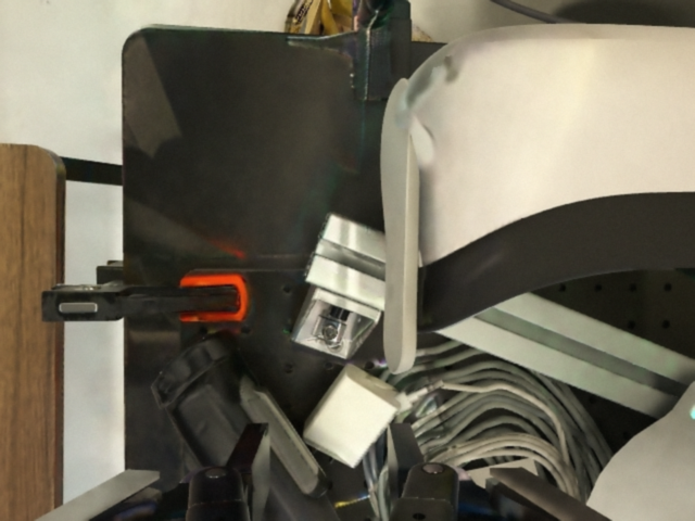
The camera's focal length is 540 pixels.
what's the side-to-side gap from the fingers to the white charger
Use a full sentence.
Taken left-right from the claw, the white charger is located 14 mm right.

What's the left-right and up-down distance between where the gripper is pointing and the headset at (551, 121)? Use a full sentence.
The lateral and vertical move bringing the gripper in line with the headset is 72 mm right and 108 mm up.

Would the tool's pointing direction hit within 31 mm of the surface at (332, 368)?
Yes

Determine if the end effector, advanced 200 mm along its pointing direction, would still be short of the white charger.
No

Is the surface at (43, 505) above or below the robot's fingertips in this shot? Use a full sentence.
The surface at (43, 505) appears below the robot's fingertips in the shot.

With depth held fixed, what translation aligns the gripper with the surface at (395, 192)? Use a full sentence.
For the TCP to aim directly at the surface at (395, 192), the required in-plane correction is 25 mm right and 88 mm up.

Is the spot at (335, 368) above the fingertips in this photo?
Yes.

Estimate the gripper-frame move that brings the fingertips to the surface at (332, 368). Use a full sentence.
Using the gripper's own axes, the move from the fingertips to the surface at (332, 368) is 4 mm left, 13 mm down and 164 mm forward.

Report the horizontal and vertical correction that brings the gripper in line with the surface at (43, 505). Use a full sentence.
The gripper is lined up with the surface at (43, 505) once it moves 204 mm left and 115 mm down.

